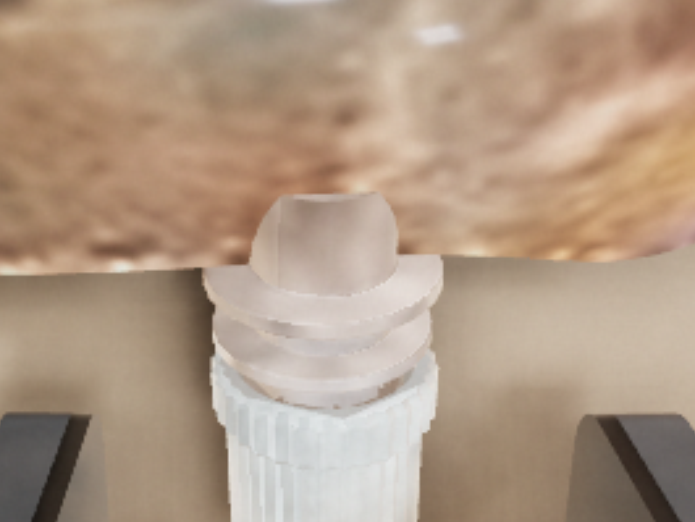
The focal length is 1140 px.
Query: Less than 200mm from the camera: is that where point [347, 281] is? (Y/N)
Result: Y.
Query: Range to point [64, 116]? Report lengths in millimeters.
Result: Maybe 71mm.
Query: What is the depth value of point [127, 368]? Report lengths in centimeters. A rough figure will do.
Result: I'd say 10cm.
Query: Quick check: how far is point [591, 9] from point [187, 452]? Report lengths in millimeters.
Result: About 57mm apart.
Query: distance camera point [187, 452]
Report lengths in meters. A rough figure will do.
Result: Around 0.11m.
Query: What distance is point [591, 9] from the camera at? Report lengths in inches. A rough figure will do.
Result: Approximately 3in.
